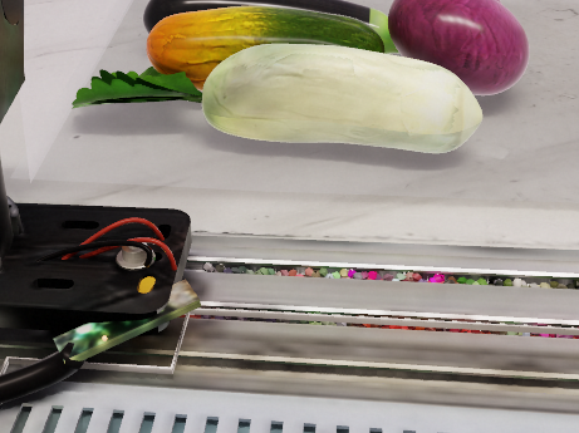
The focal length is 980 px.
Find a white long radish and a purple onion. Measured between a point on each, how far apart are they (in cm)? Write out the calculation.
White long radish: at (396, 99), depth ≈ 44.8 cm
Purple onion: at (495, 64), depth ≈ 48.2 cm
Offset in the image plane ≈ 5.9 cm
Depth offset = 48.2 - 44.8 = 3.4 cm
Distance = √(offset in the image plane² + depth offset²) = √(5.9² + 3.4²) = 6.8 cm
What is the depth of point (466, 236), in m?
0.418
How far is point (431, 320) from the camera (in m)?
0.366
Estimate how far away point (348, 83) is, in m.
0.453
